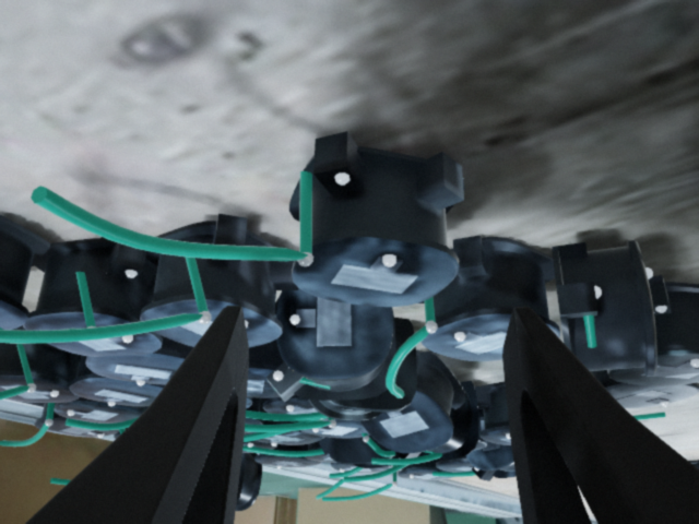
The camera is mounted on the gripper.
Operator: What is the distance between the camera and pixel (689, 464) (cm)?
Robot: About 8.2 cm.
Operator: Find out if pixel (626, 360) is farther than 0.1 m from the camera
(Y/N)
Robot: Y.
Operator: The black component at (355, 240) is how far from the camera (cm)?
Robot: About 12.8 cm.
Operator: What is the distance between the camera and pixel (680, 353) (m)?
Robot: About 0.184 m.
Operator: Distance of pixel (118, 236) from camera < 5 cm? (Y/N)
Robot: N.
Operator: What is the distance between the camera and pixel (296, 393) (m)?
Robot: About 0.197 m.
